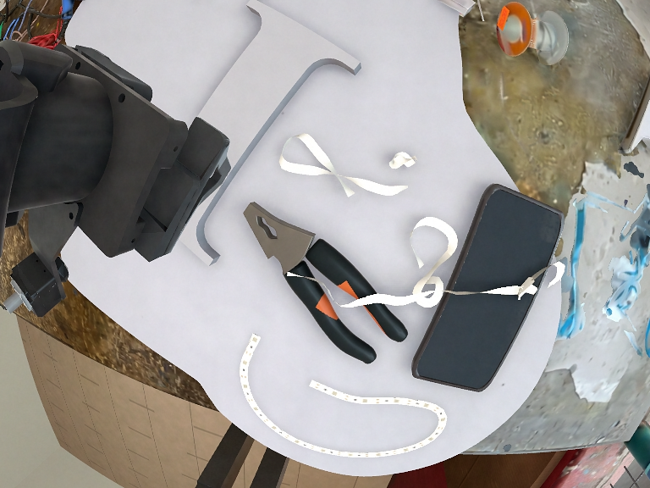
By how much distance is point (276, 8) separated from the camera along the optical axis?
0.722 feet

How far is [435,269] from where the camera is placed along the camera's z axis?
24.5cm

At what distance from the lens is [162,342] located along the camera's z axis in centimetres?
30.2

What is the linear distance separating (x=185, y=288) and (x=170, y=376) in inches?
4.90

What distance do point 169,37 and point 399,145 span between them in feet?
0.768

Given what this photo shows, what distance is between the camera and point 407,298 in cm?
23.9

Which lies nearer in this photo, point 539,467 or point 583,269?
point 583,269

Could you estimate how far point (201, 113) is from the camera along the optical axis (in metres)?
0.234

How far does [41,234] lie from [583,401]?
490 millimetres

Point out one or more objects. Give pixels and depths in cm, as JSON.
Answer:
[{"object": "curled ribbon scrap", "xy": [427, 304], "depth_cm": 23.6}, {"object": "white ribbon scrap", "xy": [305, 169], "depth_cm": 24.3}, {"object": "black smartphone", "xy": [466, 345], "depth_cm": 24.3}, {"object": "orange spool", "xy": [520, 36], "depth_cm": 17.4}, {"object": "white led strip", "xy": [367, 401], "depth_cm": 27.6}]

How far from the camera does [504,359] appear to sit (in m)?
0.239

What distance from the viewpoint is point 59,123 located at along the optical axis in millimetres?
78

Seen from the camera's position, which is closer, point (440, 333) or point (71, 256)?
point (440, 333)

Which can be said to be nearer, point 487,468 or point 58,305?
point 58,305

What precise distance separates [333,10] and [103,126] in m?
0.205

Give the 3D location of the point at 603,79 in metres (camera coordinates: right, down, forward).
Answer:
(0.254, -0.150, 0.192)

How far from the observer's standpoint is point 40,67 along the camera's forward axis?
63 mm

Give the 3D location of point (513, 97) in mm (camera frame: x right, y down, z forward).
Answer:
(153, -119, 214)
